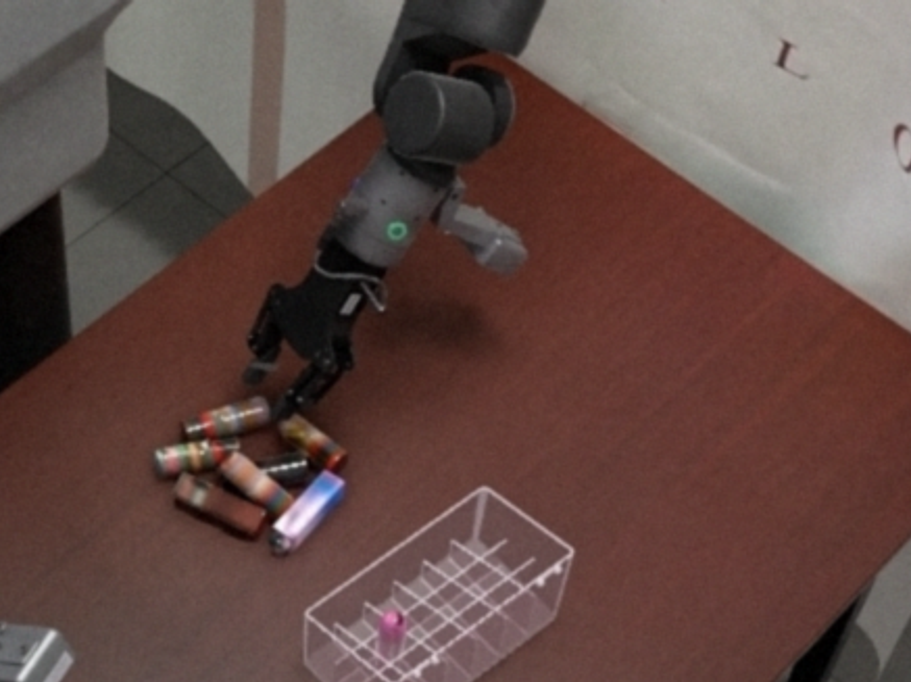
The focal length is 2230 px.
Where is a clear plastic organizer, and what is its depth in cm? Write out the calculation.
Location: (484, 549)
Edge pixels: (395, 548), (485, 669)
Size in pixels = √((485 - 395)² + (669 - 548)²) = 151 px
True size ≈ 11.2 cm
Distance from the camera = focal length × true size / size in pixels = 2230 × 11.2 / 151 = 165.4 cm
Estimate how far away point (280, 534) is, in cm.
168.0
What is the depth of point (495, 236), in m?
1.686
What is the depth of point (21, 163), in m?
1.602
